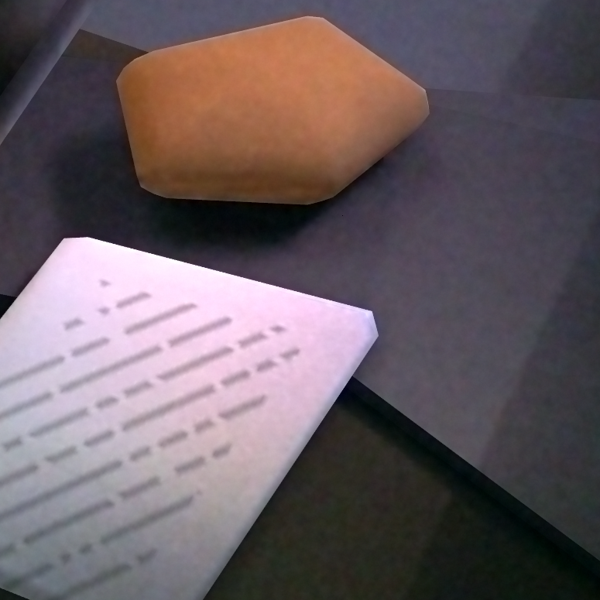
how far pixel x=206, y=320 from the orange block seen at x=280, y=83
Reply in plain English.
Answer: It's about 52 mm.
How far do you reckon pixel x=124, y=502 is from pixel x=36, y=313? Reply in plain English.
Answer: Estimated: 46 mm.
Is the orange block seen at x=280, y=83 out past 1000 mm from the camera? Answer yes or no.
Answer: no
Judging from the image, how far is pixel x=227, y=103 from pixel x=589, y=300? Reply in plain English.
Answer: 85 mm or so.
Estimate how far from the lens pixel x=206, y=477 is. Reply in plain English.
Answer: 405 mm.
